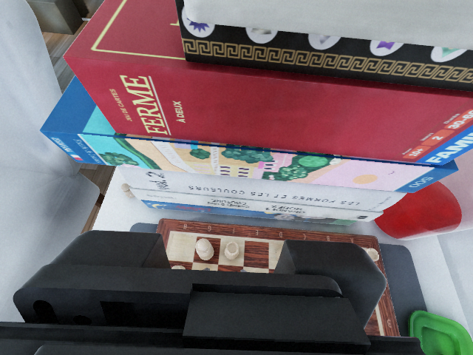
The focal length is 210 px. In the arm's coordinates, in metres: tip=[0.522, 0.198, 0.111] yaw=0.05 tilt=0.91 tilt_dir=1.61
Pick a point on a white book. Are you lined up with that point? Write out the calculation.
White book: at (223, 189)
Spot straight below the gripper: (225, 277)
Offset right in the image ≈ -0.007 m
Offset up in the image ≈ 0.087 m
Image right, in the arm's axes = (cos(yaw), sin(yaw)) = (cos(0.05), sin(0.05)) = (0.999, 0.050)
Image up, in the arm's axes = (-sin(yaw), cos(yaw)) = (-0.050, 0.999)
Move = offset right * image right + offset up * image up = -0.007 * (0.999, 0.050) + 0.087 * (-0.050, 0.999) = (-0.011, 0.087) m
Target = tip + move = (0.522, 0.198) + (-0.011, 0.087) = (0.511, 0.285) m
Distance to move = sqrt((-0.011)^2 + 0.087^2) = 0.088 m
Lined up (within 0.02 m)? 0.088 >= 0.02, so no
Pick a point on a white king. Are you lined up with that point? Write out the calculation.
White king: at (202, 244)
Spot straight below the gripper: (225, 277)
Offset right in the image ≈ -0.024 m
Offset up in the image ≈ 0.028 m
Image right, in the arm's axes = (cos(yaw), sin(yaw)) = (cos(0.05), sin(0.05)) = (0.999, 0.050)
Image up, in the arm's axes = (-sin(yaw), cos(yaw)) = (-0.050, 0.999)
Move = offset right * image right + offset up * image up = -0.024 * (0.999, 0.050) + 0.028 * (-0.050, 0.999) = (-0.025, 0.027) m
Target = tip + move = (0.522, 0.198) + (-0.025, 0.027) = (0.497, 0.225) m
Distance to move = sqrt((-0.025)^2 + 0.027^2) = 0.037 m
Lined up (within 0.02 m)? 0.037 >= 0.02, so no
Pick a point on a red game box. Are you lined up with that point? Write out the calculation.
Red game box: at (160, 89)
Spot straight below the gripper: (225, 277)
Offset right in the image ≈ -0.044 m
Offset up in the image ≈ 0.096 m
Image right, in the arm's axes = (cos(yaw), sin(yaw)) = (cos(0.05), sin(0.05)) = (0.999, 0.050)
Image up, in the arm's axes = (-sin(yaw), cos(yaw)) = (-0.050, 0.999)
Move = offset right * image right + offset up * image up = -0.044 * (0.999, 0.050) + 0.096 * (-0.050, 0.999) = (-0.049, 0.094) m
Target = tip + move = (0.522, 0.198) + (-0.049, 0.094) = (0.473, 0.292) m
Distance to move = sqrt((-0.049)^2 + 0.094^2) = 0.106 m
Lined up (within 0.02 m)? 0.106 >= 0.02, so no
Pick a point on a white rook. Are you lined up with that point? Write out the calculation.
White rook: at (232, 252)
Spot straight below the gripper: (225, 277)
Offset right in the image ≈ 0.007 m
Offset up in the image ≈ 0.025 m
Image right, in the arm's axes = (cos(yaw), sin(yaw)) = (cos(0.05), sin(0.05)) = (0.999, 0.050)
Image up, in the arm's axes = (-sin(yaw), cos(yaw)) = (-0.050, 0.999)
Move = offset right * image right + offset up * image up = 0.007 * (0.999, 0.050) + 0.025 * (-0.050, 0.999) = (0.006, 0.025) m
Target = tip + move = (0.522, 0.198) + (0.006, 0.025) = (0.528, 0.223) m
Distance to move = sqrt(0.006^2 + 0.025^2) = 0.026 m
Lined up (within 0.02 m)? 0.026 >= 0.02, so no
